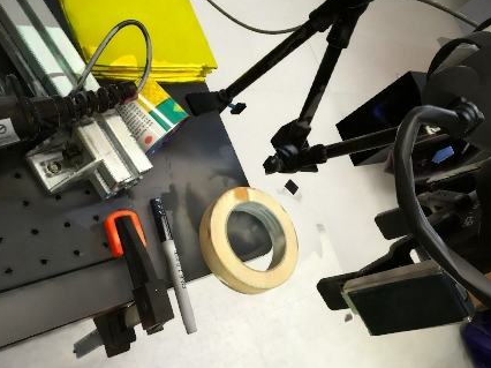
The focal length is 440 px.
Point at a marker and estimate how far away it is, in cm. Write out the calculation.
Location: (180, 288)
Opposite edges: (167, 241), (192, 333)
Size in pixels = sqrt((192 - 167)**2 + (333 - 241)**2) = 95 px
True size ~ 8.7 cm
Distance from the camera = focal length * true size / size in pixels = 440 * 8.7 / 95 = 40.3 cm
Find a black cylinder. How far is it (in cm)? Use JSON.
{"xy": [24, 117], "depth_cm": 33.1}
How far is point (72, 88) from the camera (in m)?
0.388
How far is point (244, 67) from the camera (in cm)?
176.1
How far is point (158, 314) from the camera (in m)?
0.353
